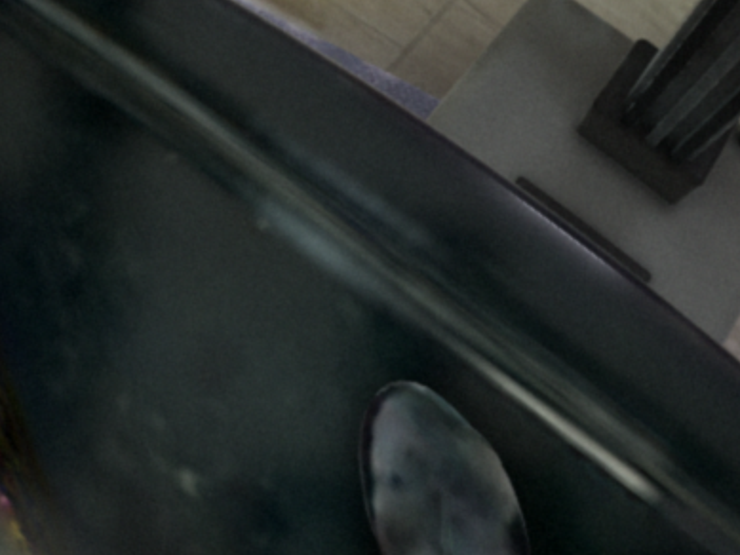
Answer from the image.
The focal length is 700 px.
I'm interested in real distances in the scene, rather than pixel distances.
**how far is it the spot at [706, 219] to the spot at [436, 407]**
82.8 cm.

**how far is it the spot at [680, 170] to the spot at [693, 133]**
7.8 cm.

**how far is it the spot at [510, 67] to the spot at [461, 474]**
82.9 cm.

